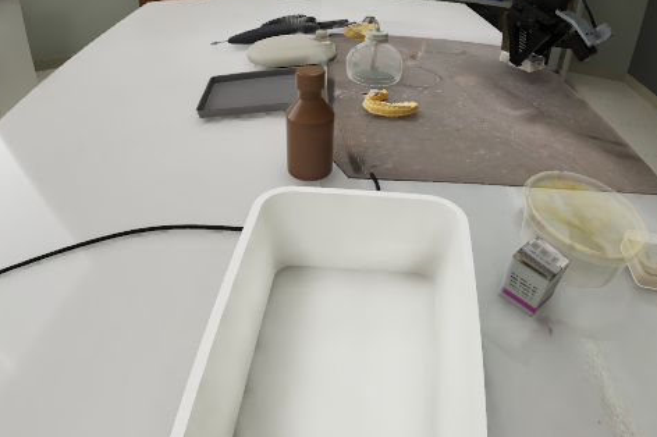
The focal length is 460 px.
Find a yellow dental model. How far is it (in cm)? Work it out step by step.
Position in the image: (373, 93)
Opposite edges: (366, 96), (407, 114)
Size in the image = √((407 - 366)² + (114 - 96)²) = 45 px
Actual size ≈ 4.9 cm
Depth = focal length × actual size / size in the image = 460 × 4.9 / 45 = 50.1 cm
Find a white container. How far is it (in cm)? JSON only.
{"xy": [345, 393], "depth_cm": 23.5}
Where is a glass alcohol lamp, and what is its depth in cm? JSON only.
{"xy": [366, 70], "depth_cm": 52.2}
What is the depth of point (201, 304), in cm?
27.8
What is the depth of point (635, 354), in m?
0.26
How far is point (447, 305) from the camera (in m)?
0.25
